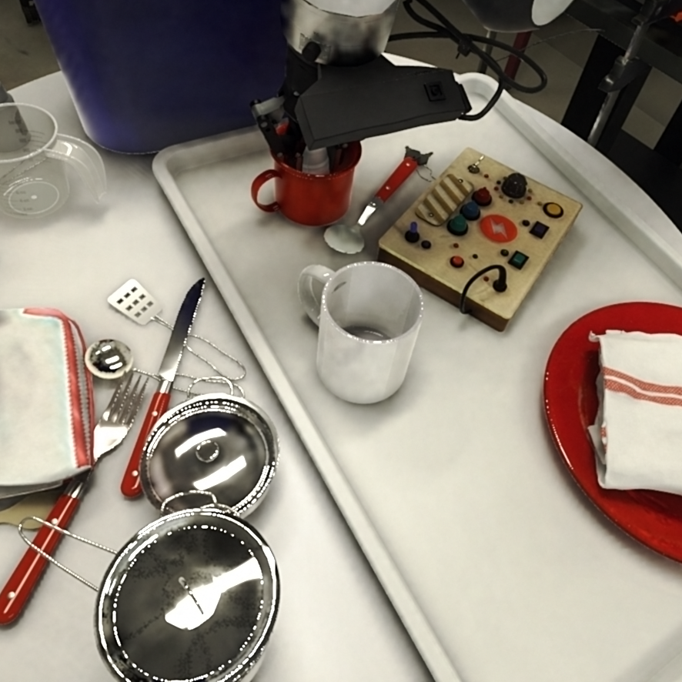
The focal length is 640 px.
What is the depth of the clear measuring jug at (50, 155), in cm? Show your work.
True size ≈ 9.6 cm
Endpoints: (50, 113), (50, 213)
Apparent size = 213 − 113 = 100 px
Distance = focal length × true size / apparent size = 640 × 9.6 / 100 = 61.4 cm
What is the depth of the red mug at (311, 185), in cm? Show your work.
True size ≈ 10.2 cm
Endpoints: (250, 191), (353, 181)
Apparent size = √((353 − 250)² + (191 − 181)²) = 103 px
Distance = focal length × true size / apparent size = 640 × 10.2 / 103 = 63.4 cm
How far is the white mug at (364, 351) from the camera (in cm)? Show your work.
True size ≈ 12.1 cm
Endpoints: (359, 262), (367, 403)
Apparent size = √((367 − 359)² + (403 − 262)²) = 141 px
Distance = focal length × true size / apparent size = 640 × 12.1 / 141 = 54.9 cm
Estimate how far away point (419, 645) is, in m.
0.421
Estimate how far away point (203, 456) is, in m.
0.453
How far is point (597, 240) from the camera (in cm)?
71.6
